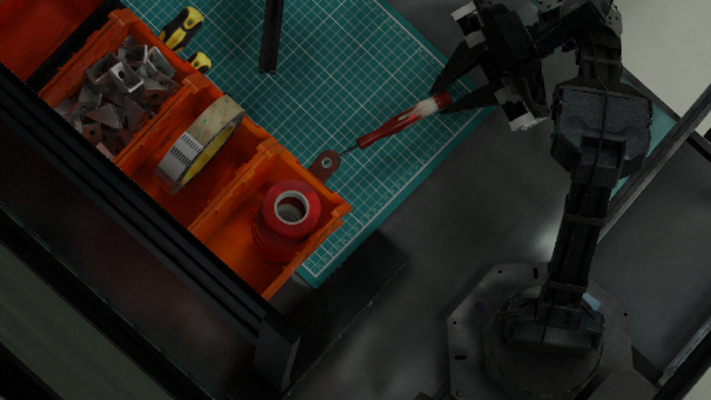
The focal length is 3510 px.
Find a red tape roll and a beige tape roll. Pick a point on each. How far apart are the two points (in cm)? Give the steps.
Red tape roll: pixel (270, 240), depth: about 366.7 cm
Beige tape roll: pixel (203, 151), depth: about 363.9 cm
Difference in the image plane: about 11.6 cm
Depth difference = 366.7 - 363.9 = 2.8 cm
Total distance = sqrt(difference in the image plane^2 + depth difference^2) = sqrt(11.6^2 + 2.8^2) = 11.9 cm
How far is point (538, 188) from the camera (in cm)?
399.9
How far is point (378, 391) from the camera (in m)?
3.931
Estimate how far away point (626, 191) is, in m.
3.984
